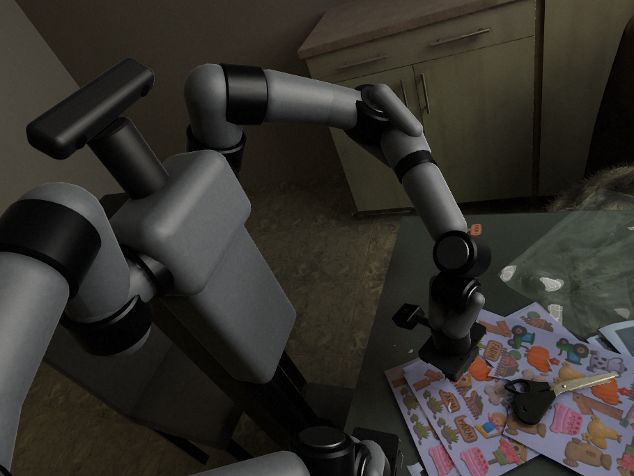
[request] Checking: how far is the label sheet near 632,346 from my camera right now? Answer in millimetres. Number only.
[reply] 646
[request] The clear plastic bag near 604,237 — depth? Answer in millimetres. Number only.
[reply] 820
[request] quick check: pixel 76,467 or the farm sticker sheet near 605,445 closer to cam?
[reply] farm sticker sheet near 605,445
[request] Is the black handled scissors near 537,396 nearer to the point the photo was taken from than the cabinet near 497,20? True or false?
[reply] True
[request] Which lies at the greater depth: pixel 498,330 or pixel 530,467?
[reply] pixel 498,330
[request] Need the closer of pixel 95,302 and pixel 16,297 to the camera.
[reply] pixel 16,297
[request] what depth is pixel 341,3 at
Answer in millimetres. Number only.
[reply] 2009
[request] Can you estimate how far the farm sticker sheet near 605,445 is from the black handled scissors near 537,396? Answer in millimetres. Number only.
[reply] 100
